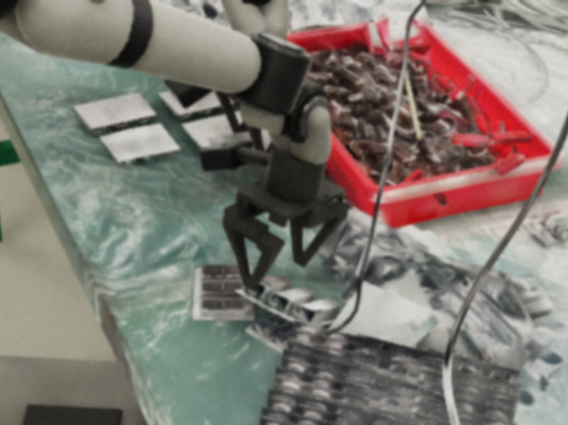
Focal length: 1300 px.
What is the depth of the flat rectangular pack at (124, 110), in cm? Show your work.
True size ≈ 8.8 cm
Opposite edges: (82, 119), (148, 105)
Size in the image = √((148 − 82)² + (119 − 105)²) = 67 px
Depth = focal length × true size / size in the image = 1300 × 8.8 / 67 = 170.7 cm
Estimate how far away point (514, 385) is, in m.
1.20
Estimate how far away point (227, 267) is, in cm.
139.6
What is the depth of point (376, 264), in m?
1.37
